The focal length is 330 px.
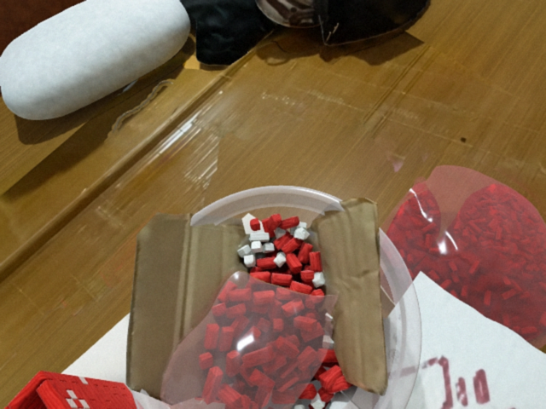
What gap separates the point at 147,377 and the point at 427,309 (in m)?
0.209

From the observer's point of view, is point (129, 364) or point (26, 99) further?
point (26, 99)

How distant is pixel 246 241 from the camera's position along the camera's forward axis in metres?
0.276

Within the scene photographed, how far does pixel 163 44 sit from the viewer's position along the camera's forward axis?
1008 mm

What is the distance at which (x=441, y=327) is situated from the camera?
0.827 feet

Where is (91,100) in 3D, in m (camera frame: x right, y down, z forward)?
(-0.559, -0.322, 1.027)

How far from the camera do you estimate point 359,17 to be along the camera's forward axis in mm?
899

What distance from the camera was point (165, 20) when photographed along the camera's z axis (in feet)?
3.229

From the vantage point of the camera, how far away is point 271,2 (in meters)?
0.950

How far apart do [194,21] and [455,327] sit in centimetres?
116.1

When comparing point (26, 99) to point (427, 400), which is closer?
point (427, 400)

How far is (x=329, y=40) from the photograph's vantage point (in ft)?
2.936

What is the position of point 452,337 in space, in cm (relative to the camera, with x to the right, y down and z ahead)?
(13.3, 9.9, 24.6)

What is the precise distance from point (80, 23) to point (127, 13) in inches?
5.52

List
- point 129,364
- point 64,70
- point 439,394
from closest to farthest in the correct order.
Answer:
point 129,364, point 439,394, point 64,70

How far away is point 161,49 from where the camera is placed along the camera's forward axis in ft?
3.332

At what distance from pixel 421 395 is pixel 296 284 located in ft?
0.359
